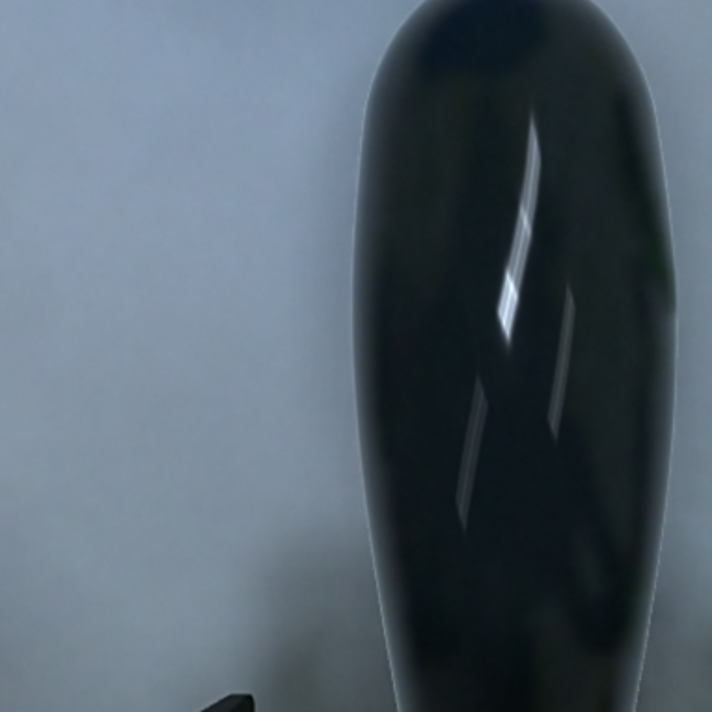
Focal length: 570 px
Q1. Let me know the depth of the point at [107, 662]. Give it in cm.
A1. 13.6 cm

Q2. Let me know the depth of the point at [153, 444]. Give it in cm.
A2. 12.6 cm

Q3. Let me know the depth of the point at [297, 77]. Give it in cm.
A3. 10.5 cm

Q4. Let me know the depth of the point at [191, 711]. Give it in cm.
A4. 13.1 cm

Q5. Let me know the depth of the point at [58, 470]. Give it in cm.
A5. 13.4 cm

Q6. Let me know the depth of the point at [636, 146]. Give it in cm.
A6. 5.6 cm

